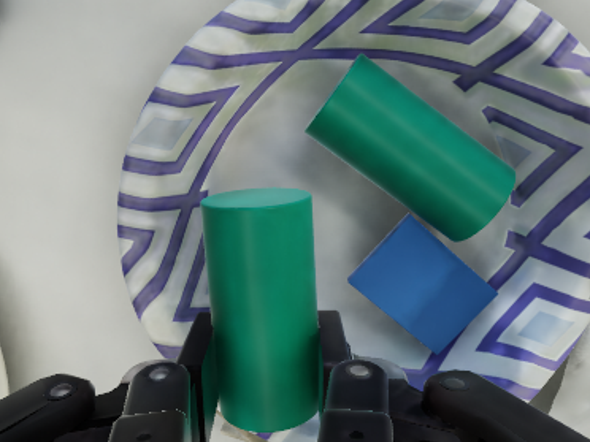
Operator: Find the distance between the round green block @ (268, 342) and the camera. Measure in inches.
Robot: 5.3 in
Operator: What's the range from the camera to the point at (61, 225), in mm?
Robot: 191 mm
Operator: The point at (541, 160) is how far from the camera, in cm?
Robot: 16.8 cm
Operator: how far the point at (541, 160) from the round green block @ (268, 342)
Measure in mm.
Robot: 102 mm
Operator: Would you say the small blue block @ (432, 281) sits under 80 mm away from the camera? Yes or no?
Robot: no
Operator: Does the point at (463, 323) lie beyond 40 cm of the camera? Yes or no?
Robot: no
